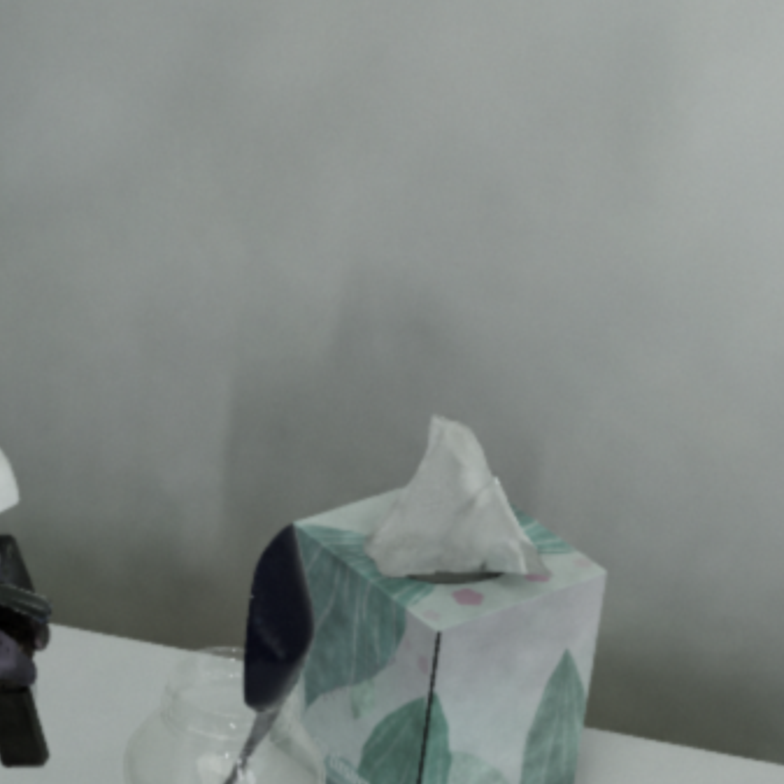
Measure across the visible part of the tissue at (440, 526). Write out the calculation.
Real span ≈ 7.1 cm
Edges: (377, 563), (502, 491)
Apparent span = √((502 - 377)² + (563 - 491)²) = 144 px
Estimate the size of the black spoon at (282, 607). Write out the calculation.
Real span ≈ 8.2 cm
Edges: (273, 709), (290, 526)
Apparent span = √((290 - 273)² + (709 - 526)²) = 184 px
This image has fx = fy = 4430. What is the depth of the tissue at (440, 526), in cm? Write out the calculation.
Depth = focal length · real span / apparent span = 4430 · 7.1 / 144 = 218.4 cm
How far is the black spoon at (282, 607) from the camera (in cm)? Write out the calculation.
Depth = focal length · real span / apparent span = 4430 · 8.2 / 184 = 197.4 cm
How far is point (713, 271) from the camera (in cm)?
234.7
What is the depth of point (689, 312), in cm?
236.3
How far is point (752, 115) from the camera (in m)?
2.297
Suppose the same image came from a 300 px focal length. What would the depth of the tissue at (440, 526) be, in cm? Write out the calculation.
Depth = focal length · real span / apparent span = 300 · 7.1 / 144 = 14.8 cm
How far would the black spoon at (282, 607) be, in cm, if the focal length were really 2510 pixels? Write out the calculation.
Depth = focal length · real span / apparent span = 2510 · 8.2 / 184 = 111.9 cm
